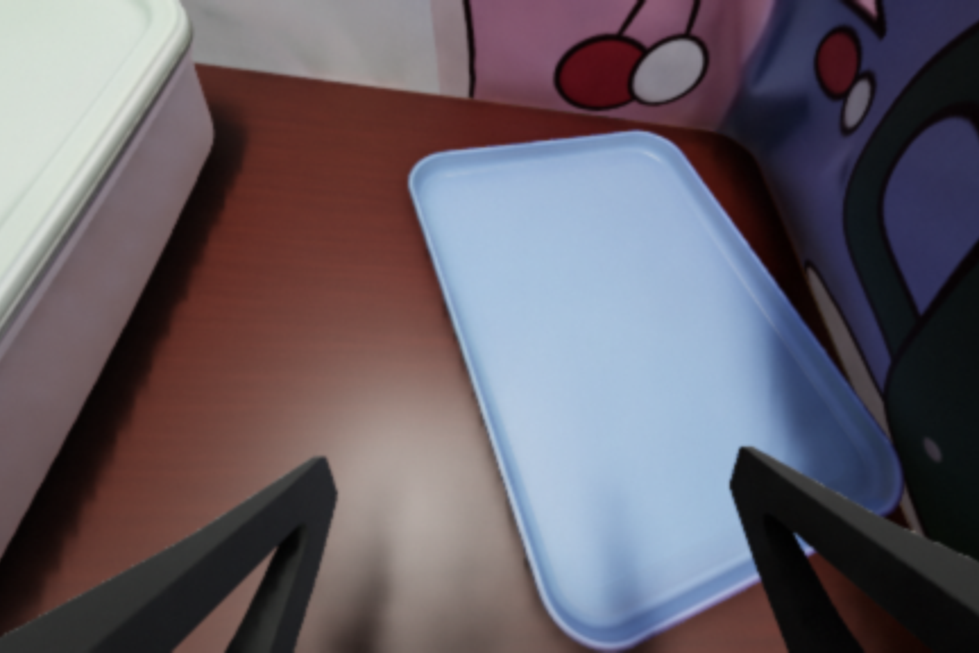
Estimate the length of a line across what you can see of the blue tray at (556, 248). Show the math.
True size ~ 31.4 cm
Edges: (519, 143), (750, 586)
Apparent size = sqrt((750 - 519)**2 + (586 - 143)**2) = 500 px
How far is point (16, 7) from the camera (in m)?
0.22
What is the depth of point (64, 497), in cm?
19.1
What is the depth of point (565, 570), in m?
0.20
